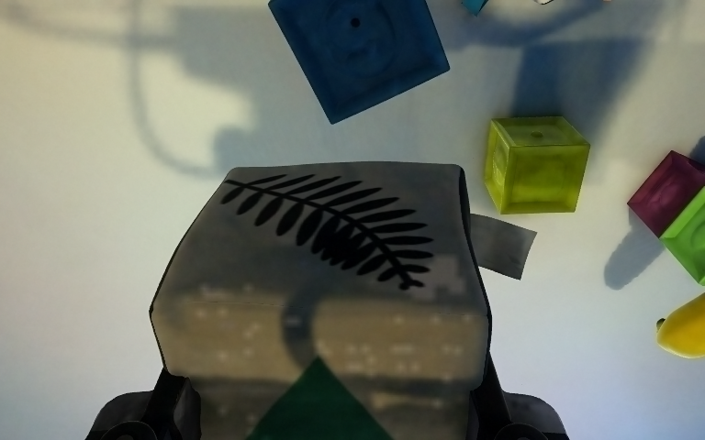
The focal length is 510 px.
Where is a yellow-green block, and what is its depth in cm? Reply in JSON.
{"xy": [552, 165], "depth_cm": 35.1}
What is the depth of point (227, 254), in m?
0.12
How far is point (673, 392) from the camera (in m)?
0.55
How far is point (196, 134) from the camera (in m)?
0.39
